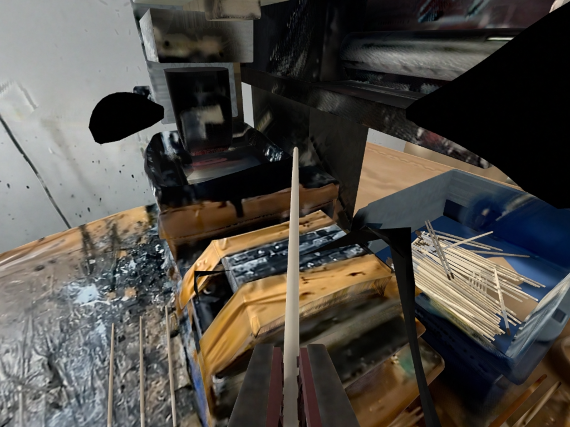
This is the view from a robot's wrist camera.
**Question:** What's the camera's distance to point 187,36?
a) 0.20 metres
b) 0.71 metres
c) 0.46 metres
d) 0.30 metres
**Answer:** a) 0.20 metres

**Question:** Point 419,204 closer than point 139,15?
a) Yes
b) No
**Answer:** b) No

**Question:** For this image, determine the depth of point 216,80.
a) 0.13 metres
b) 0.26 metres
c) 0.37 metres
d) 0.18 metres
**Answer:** b) 0.26 metres

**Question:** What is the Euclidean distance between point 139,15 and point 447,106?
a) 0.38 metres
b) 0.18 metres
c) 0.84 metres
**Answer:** a) 0.38 metres

